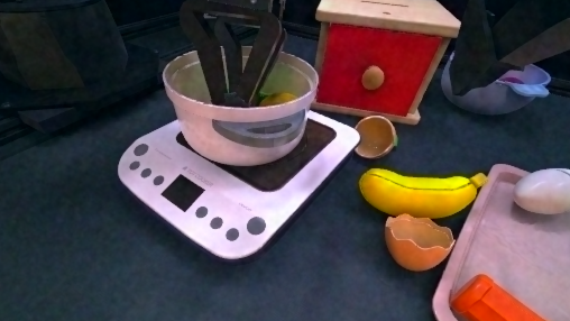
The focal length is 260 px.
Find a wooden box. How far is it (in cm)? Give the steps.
Pixel: (385, 69)
Edges: (317, 50), (438, 63)
Span in pixels = sqrt((438 - 317)^2 + (63 - 50)^2) = 122 px
Real span ≈ 13.4 cm
Distance = focal length * real span / span in pixels = 260 * 13.4 / 122 = 28.6 cm
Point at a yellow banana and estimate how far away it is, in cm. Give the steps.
Pixel: (391, 198)
Edges: (361, 191), (475, 196)
Span in pixels = sqrt((475 - 361)^2 + (196 - 191)^2) = 114 px
Real span ≈ 8.7 cm
Distance = focal length * real span / span in pixels = 260 * 8.7 / 114 = 19.8 cm
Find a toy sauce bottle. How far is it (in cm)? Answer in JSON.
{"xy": [489, 318], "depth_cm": 14.6}
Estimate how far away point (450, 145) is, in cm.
30.8
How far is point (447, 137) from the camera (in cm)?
31.9
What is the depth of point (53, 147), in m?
0.263
